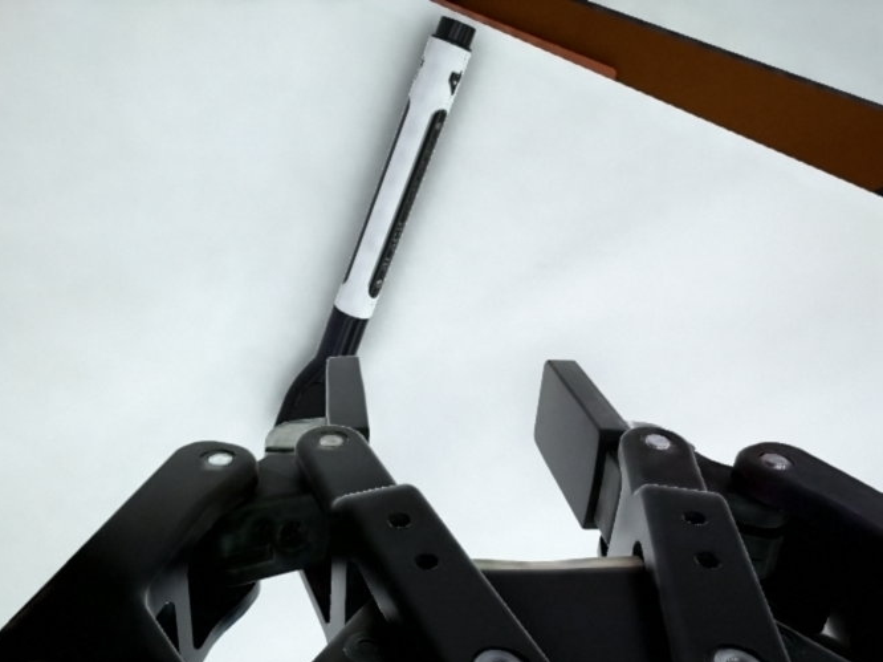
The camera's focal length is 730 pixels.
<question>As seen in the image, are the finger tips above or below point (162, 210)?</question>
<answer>In the image, the finger tips are below point (162, 210).</answer>
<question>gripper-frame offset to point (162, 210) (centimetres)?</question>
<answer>Using the gripper's own axes, the move from the fingertips to point (162, 210) is 7.0 centimetres left, 3.4 centimetres up and 4.3 centimetres forward.</answer>
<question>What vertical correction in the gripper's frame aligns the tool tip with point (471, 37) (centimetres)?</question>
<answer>In the end effector's frame, the vertical correction needed to align with point (471, 37) is 7.5 centimetres up.</answer>
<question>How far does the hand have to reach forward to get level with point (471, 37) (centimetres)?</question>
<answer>Along where the gripper points, the separation between its tips and point (471, 37) is 3.3 centimetres.</answer>
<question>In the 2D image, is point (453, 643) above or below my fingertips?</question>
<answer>In the 2D image, point (453, 643) is below the fingertips.</answer>
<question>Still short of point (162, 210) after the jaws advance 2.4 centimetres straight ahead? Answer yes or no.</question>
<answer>Yes.</answer>
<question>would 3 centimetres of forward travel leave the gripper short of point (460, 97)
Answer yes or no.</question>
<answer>Yes.</answer>
